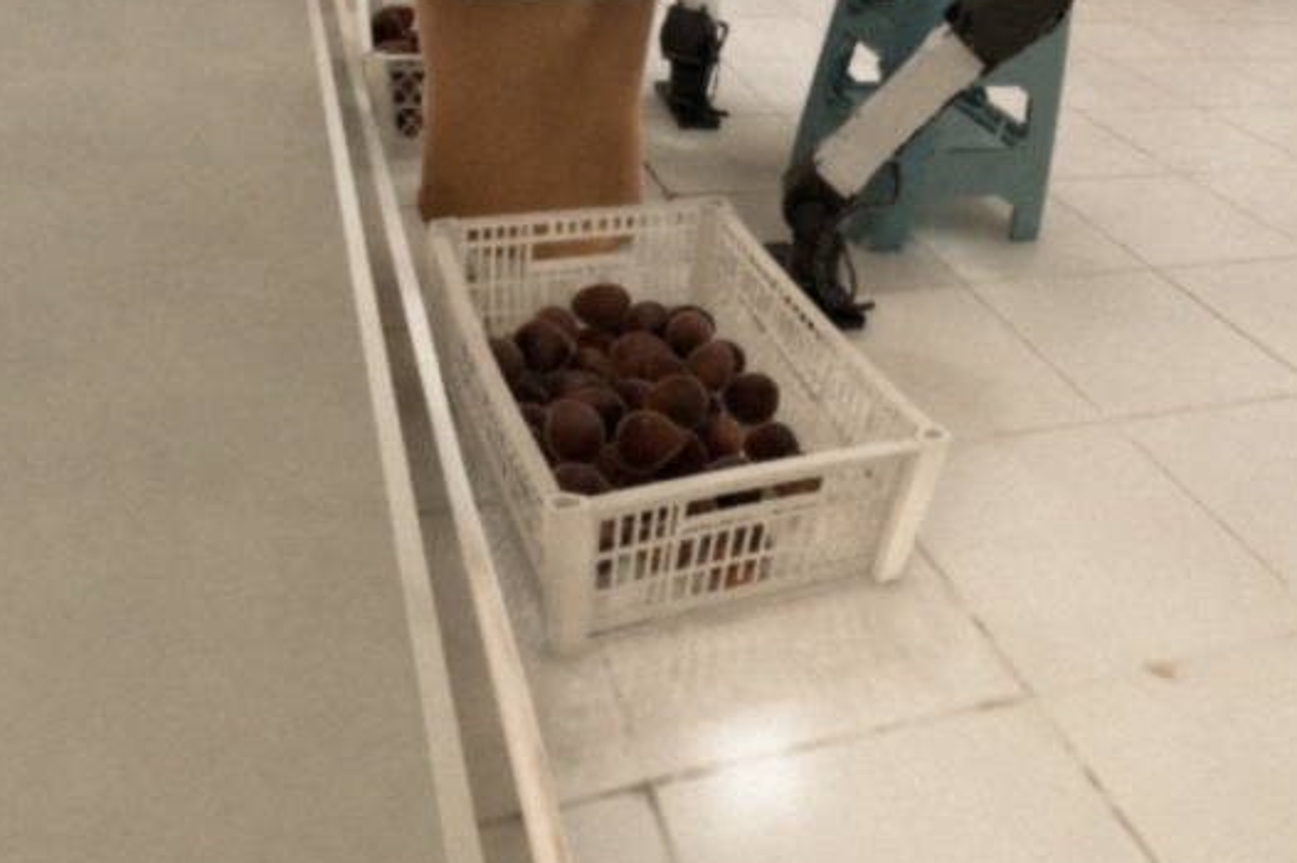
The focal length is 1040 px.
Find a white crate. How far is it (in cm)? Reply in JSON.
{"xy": [807, 563], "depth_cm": 81.5}
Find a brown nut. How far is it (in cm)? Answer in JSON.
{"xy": [753, 393], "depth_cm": 96.5}
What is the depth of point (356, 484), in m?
0.884
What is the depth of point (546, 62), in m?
1.114
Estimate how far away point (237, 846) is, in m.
0.613
